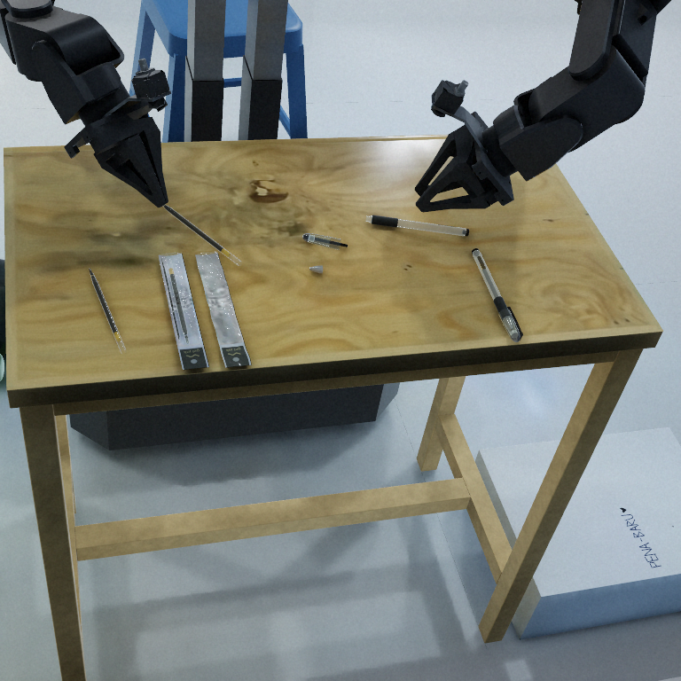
Not the pixel distance, the real one: how far is the empty refill packet located at (222, 318) from point (430, 277)?
(1) 34.3 cm
(2) 24.5 cm
Answer:
2
Give the depth of the empty refill packet located at (222, 318) relative to the camera.
(1) 99.5 cm
(2) 23.7 cm
(3) 48.6 cm
(4) 203.9 cm
Answer:
1
Depth reading at the pen refill located at (108, 313)?
(1) 97.9 cm
(2) 206.6 cm
Answer:
1
